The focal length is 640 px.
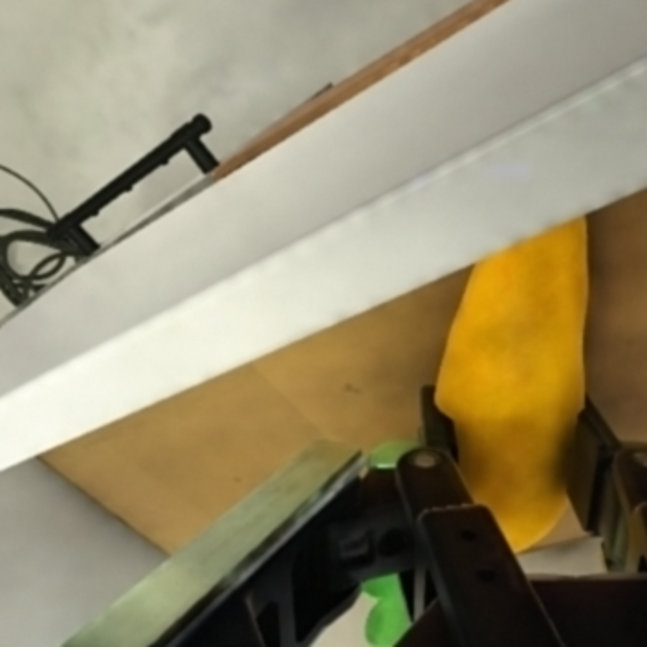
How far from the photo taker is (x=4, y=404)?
4.54 inches

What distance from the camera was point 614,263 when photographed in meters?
0.14

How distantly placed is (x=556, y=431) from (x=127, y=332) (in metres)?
0.09

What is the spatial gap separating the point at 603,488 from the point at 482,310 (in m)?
0.05

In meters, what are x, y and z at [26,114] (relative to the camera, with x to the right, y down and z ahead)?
(-0.317, -0.230, 0.773)

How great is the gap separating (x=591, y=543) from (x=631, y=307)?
0.11 meters

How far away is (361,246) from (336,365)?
4.23 inches

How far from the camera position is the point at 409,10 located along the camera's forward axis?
0.57 metres

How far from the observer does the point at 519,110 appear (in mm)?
67

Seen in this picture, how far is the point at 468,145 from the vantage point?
2.66 inches

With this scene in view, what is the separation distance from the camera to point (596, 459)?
128 millimetres

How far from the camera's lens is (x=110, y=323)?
11.1 centimetres

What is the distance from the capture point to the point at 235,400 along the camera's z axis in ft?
0.67

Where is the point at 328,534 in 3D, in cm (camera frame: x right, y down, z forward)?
(0.2, 3.8, 11.6)

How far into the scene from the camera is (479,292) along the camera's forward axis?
130 mm

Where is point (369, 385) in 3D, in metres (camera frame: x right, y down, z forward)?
(0.015, 0.018, 0.184)
